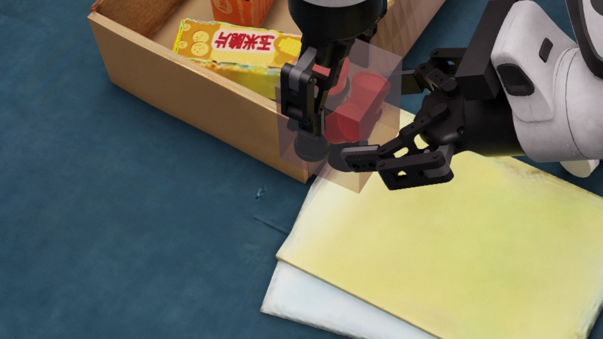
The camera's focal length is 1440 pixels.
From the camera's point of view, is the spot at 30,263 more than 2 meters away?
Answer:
no
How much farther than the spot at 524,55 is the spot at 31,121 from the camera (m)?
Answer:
about 0.42 meters
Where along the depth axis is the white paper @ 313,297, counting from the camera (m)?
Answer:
about 1.36 meters
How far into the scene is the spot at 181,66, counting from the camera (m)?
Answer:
about 1.39 meters
